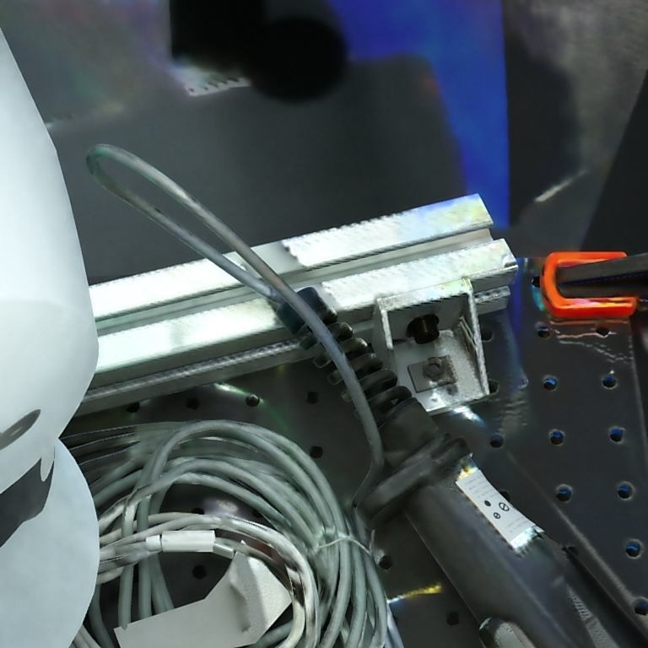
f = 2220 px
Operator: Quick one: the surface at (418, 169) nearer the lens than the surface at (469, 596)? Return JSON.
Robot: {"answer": false}
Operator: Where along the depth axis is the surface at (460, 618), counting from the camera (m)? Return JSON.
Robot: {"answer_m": 0.889}
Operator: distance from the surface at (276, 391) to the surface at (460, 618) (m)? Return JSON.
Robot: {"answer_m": 0.124}
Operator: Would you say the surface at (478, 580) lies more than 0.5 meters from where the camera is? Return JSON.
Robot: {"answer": true}
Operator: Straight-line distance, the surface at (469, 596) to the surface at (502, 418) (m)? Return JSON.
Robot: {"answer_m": 0.102}
